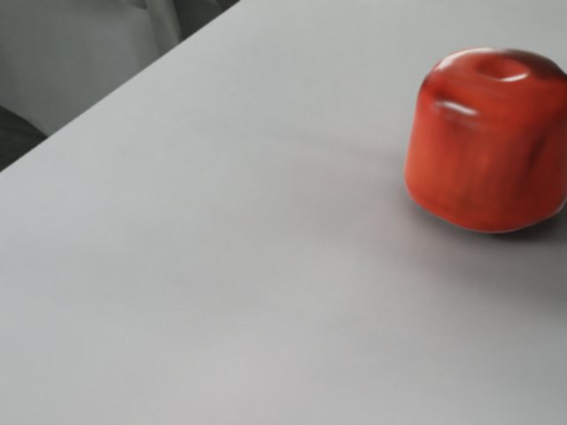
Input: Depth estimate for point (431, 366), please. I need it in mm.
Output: Roughly 253 mm from the viewpoint.
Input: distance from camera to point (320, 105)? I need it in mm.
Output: Point (320, 105) sits about 377 mm away.
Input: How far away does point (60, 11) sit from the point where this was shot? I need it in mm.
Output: 524 mm.
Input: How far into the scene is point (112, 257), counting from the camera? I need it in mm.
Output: It's about 293 mm away.
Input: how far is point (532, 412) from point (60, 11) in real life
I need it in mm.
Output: Close to 375 mm.
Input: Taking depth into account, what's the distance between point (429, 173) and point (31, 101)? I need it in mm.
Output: 340 mm
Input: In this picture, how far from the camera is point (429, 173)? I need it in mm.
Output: Looks like 298 mm.
